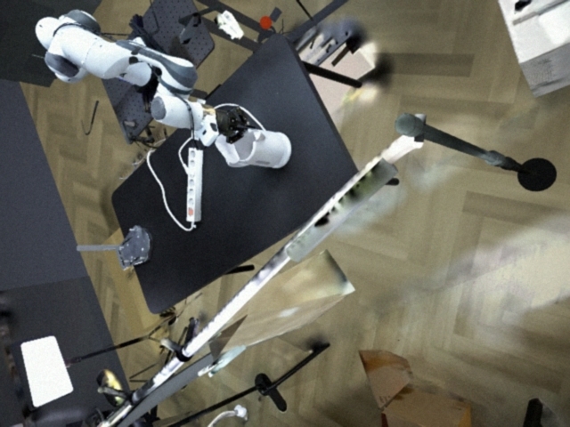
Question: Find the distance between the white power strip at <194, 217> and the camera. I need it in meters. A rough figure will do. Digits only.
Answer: 1.8

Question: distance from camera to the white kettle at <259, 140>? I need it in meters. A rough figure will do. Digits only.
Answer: 1.4

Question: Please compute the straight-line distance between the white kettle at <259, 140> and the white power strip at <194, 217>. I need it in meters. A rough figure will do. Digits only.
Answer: 0.6

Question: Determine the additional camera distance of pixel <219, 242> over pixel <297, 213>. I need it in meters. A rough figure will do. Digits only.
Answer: 0.2

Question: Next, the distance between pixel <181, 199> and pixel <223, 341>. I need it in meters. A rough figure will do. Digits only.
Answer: 1.0

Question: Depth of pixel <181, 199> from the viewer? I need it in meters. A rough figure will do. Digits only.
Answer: 1.9

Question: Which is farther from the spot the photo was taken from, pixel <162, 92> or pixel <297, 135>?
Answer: pixel <297, 135>

